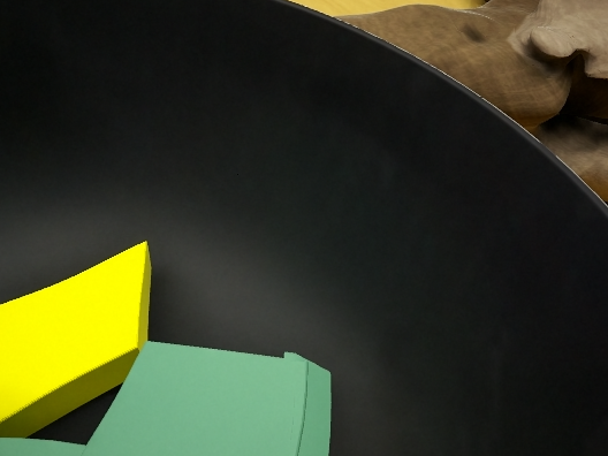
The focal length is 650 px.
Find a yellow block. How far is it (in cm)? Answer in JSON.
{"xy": [90, 316], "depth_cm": 12.1}
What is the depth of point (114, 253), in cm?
14.2
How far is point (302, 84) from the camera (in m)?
0.125
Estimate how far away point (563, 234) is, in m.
0.096
